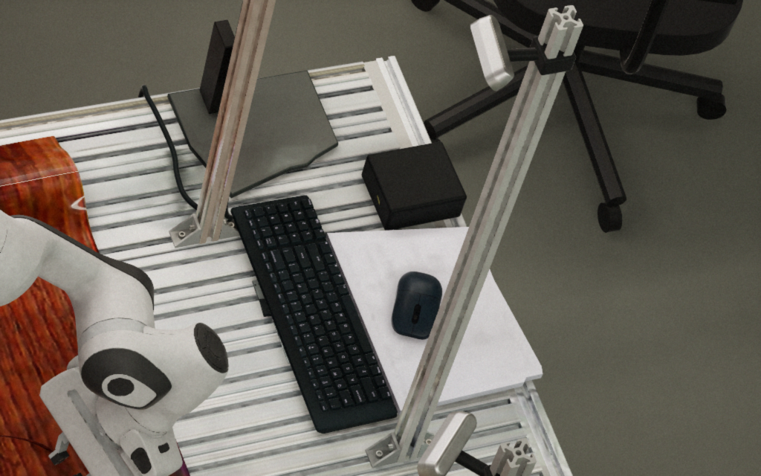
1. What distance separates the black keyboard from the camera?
3.46 m
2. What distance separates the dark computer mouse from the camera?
3.45 m
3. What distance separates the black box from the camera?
3.57 m
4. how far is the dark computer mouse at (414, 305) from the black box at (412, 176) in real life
0.22 m
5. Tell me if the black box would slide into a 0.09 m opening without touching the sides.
nope
